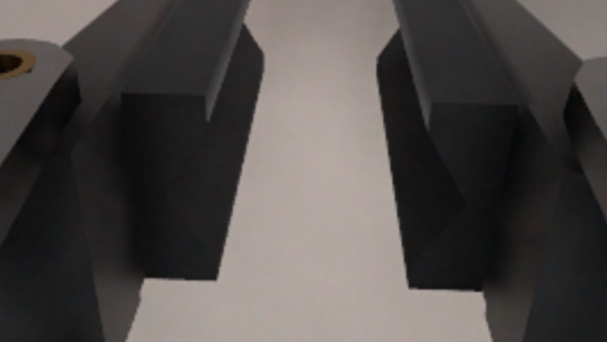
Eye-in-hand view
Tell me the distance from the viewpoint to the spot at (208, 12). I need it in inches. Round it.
3 in
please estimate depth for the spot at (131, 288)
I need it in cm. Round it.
6 cm
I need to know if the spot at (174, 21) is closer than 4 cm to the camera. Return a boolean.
False
